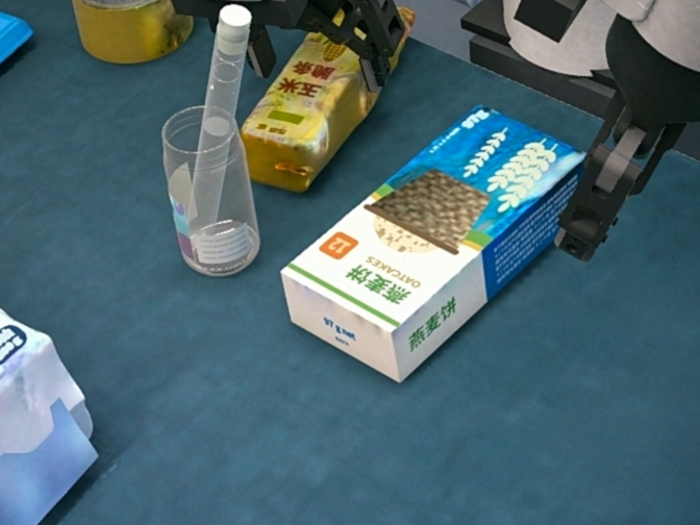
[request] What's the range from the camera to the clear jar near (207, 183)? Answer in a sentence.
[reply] From the viewpoint of this photo, the clear jar near (207, 183) is 4.3 feet away.
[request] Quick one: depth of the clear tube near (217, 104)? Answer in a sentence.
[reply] Along the camera's viewing axis, the clear tube near (217, 104) is 4.2 feet out.
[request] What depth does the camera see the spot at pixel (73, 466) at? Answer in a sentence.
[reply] From the lens, the spot at pixel (73, 466) is about 4.0 feet away.
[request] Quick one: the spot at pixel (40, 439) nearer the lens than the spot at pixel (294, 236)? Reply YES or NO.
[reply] YES
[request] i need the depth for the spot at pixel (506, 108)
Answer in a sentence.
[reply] The spot at pixel (506, 108) has a depth from the camera of 4.8 feet.
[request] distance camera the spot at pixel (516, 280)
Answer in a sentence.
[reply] From where the picture was taken, the spot at pixel (516, 280) is about 4.4 feet away.
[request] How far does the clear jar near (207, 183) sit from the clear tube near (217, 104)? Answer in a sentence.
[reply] As the crow flies, the clear tube near (217, 104) to the clear jar near (207, 183) is 0.2 feet.
